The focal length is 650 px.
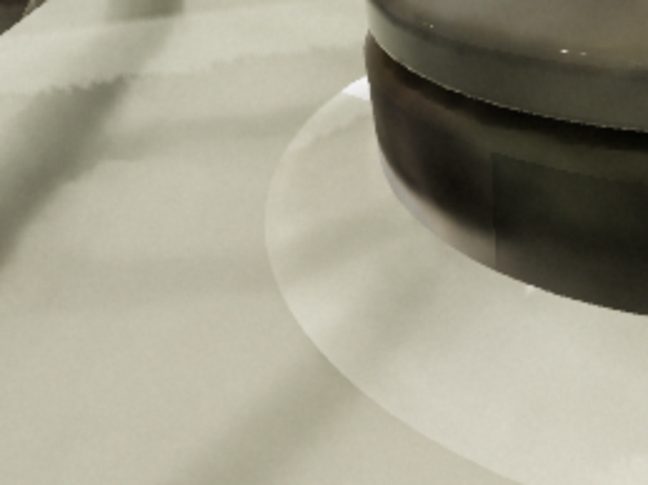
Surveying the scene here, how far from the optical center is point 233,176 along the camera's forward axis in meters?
0.10

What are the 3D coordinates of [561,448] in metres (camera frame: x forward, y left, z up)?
(0.054, -0.021, -0.017)

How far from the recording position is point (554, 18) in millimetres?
54

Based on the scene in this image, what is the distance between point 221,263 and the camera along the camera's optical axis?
86 millimetres

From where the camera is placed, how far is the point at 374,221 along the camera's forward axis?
80mm

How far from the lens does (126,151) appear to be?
0.381ft

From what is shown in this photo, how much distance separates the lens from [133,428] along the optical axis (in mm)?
67

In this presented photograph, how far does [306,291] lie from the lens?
77 millimetres

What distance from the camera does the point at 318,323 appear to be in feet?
0.24

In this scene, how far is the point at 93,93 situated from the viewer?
0.460 feet

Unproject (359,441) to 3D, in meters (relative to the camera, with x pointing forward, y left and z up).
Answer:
(0.061, -0.004, -0.018)
